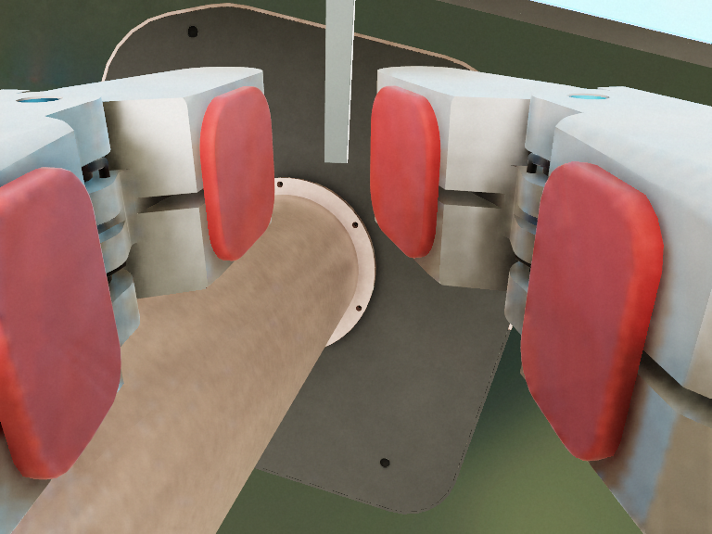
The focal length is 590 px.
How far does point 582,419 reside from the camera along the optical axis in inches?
2.45

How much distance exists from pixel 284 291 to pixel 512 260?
0.264 meters

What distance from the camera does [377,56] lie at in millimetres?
581

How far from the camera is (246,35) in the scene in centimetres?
59.5

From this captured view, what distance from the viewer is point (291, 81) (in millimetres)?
598

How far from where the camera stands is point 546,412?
0.071 meters

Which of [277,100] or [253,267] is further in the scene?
[277,100]

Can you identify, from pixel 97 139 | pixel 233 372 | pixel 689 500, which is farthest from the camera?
pixel 233 372

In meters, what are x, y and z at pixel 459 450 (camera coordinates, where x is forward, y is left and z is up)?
(0.650, -0.115, -0.203)

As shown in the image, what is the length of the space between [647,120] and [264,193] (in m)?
0.078

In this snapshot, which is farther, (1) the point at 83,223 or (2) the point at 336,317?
(2) the point at 336,317

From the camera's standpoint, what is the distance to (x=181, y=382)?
0.216 m

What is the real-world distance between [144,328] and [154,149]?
13.9 cm

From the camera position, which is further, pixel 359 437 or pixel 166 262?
pixel 359 437

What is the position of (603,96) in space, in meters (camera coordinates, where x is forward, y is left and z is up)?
(0.087, -0.037, 0.025)

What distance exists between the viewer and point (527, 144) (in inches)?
3.49

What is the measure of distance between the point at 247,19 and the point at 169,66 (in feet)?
0.315

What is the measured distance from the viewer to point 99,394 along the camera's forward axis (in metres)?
0.070

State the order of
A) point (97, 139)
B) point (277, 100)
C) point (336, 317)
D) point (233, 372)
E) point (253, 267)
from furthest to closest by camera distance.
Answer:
point (277, 100), point (336, 317), point (253, 267), point (233, 372), point (97, 139)

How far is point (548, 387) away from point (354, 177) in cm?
54.8

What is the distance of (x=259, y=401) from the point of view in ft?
0.912

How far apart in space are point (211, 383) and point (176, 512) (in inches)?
2.18

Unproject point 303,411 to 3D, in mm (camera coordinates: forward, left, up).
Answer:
(667, 60, -164)
